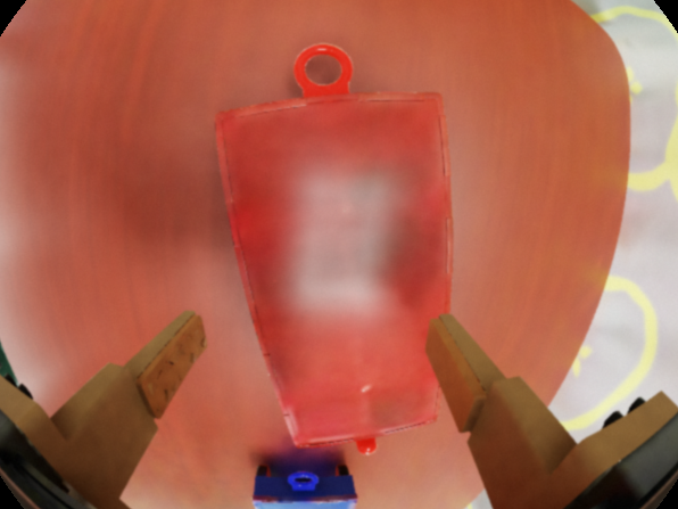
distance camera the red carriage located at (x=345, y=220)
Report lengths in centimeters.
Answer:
The red carriage located at (x=345, y=220) sits about 8.7 centimeters away.
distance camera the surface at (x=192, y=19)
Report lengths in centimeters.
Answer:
The surface at (x=192, y=19) sits about 9.3 centimeters away.
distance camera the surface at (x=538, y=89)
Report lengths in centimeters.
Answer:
The surface at (x=538, y=89) sits about 12.2 centimeters away.
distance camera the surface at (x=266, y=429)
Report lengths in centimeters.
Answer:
The surface at (x=266, y=429) sits about 16.7 centimeters away.
